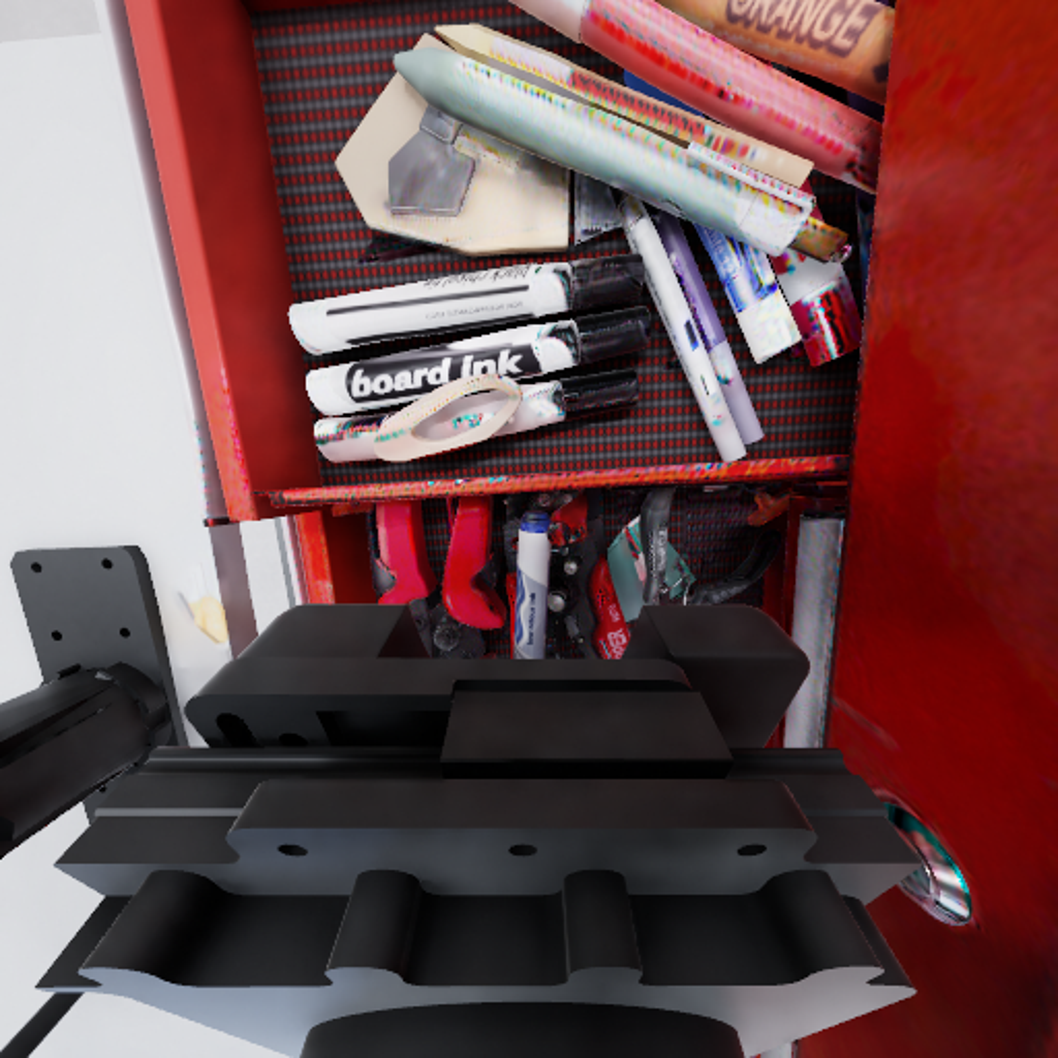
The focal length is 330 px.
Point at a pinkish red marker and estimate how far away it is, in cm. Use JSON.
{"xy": [794, 125], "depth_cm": 8.6}
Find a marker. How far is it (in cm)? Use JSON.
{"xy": [397, 313], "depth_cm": 10.2}
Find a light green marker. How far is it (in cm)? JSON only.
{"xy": [620, 160], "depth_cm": 9.0}
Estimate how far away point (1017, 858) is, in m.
0.063
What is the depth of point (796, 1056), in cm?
12.6
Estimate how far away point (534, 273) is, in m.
0.100
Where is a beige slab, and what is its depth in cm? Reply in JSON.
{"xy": [494, 203], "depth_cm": 10.7}
